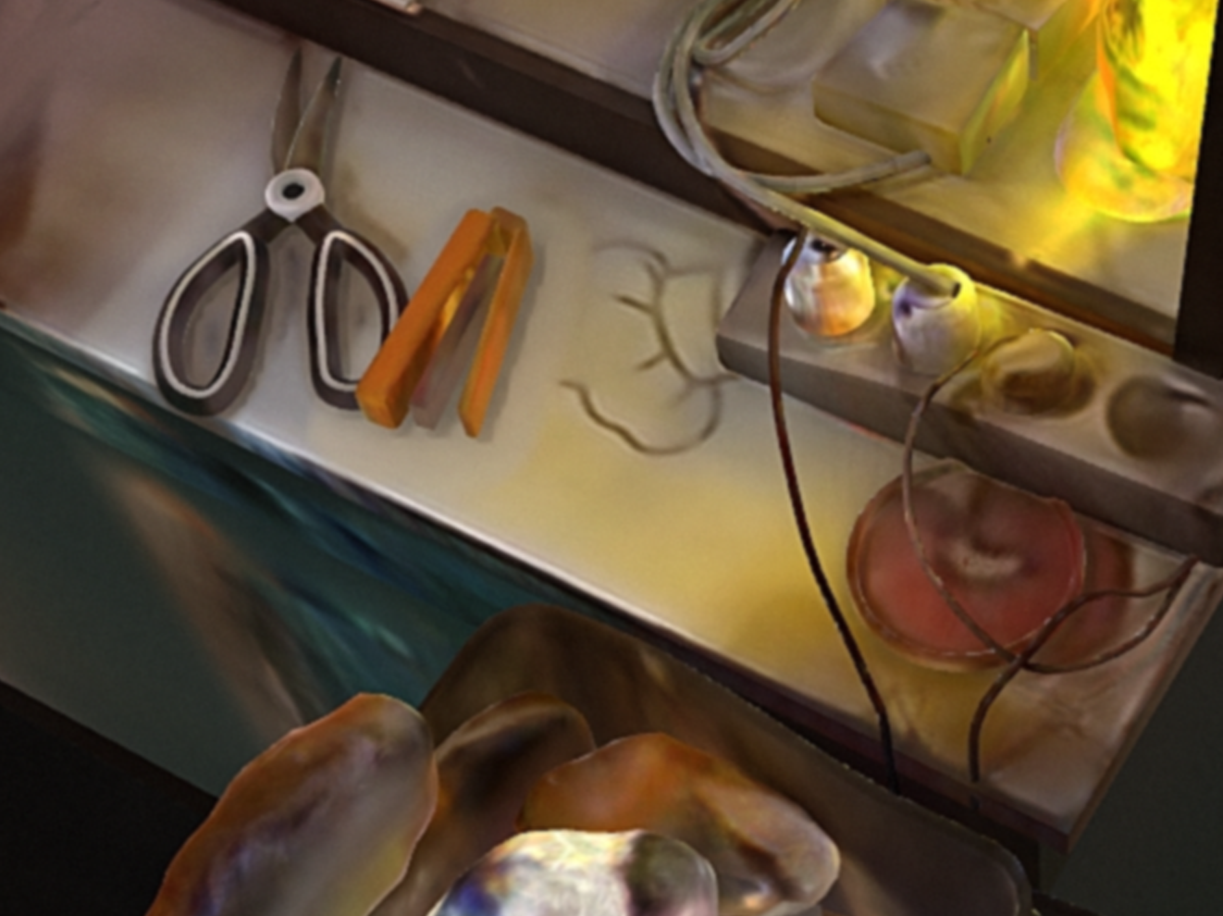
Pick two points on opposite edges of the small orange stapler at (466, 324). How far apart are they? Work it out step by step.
True size ≈ 4.0 cm
Edge pixels: (407, 305), (508, 338)
Apparent size = √((508 - 407)² + (338 - 305)²) = 106 px
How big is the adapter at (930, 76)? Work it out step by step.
True size ≈ 6.8 cm
Edge pixels: (845, 43), (1011, 109)
Apparent size = √((1011 - 845)² + (109 - 43)²) = 179 px
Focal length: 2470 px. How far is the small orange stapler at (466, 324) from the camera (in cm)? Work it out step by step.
Distance from the camera = focal length × true size / apparent size = 2470 × 4.0 / 106 = 93.2 cm
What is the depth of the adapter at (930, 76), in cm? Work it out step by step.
Distance from the camera = focal length × true size / apparent size = 2470 × 6.8 / 179 = 93.8 cm
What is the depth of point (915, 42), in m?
0.935
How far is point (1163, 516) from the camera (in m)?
0.878
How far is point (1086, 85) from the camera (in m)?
0.945
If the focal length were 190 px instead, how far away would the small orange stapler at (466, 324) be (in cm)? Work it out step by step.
Distance from the camera = focal length × true size / apparent size = 190 × 4.0 / 106 = 7.2 cm
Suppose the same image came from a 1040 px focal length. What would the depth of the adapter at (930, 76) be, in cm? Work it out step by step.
Distance from the camera = focal length × true size / apparent size = 1040 × 6.8 / 179 = 39.5 cm
